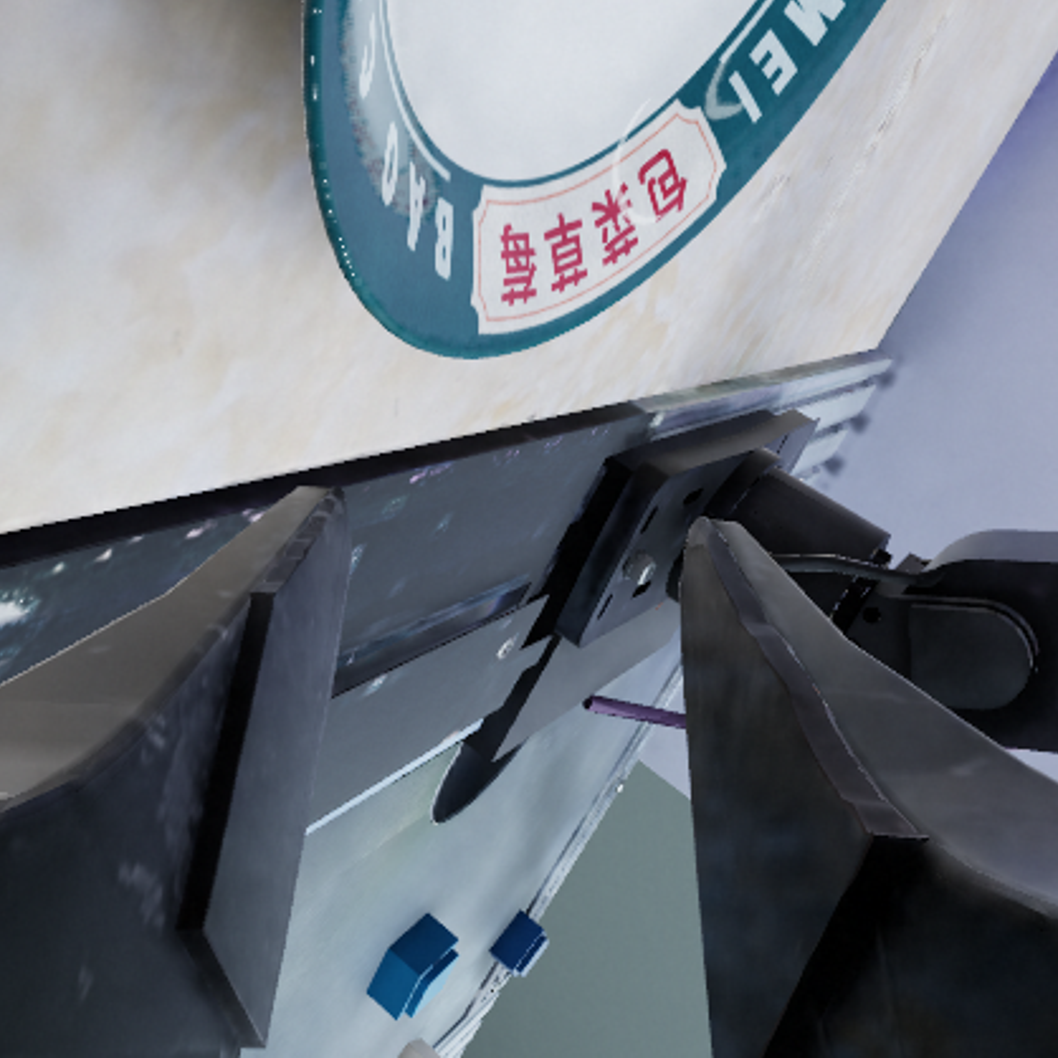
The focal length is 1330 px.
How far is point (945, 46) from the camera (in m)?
0.484
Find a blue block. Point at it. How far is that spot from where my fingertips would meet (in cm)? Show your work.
Where the fingertips would meet: at (502, 503), depth ≈ 14.5 cm
Blue block: at (403, 988), depth ≈ 59.2 cm
Forward = object depth - fingertip depth = 59.2 - 14.5 = 44.7 cm
Right of the fingertips ≈ -3.2 cm
Down from the fingertips ≈ 23.4 cm
Total distance = sqrt(forward^2 + right^2 + down^2) = sqrt(44.7^2 + (-3.2)^2 + 23.4^2) = 50.6 cm
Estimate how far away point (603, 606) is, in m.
0.447
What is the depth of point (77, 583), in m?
0.219
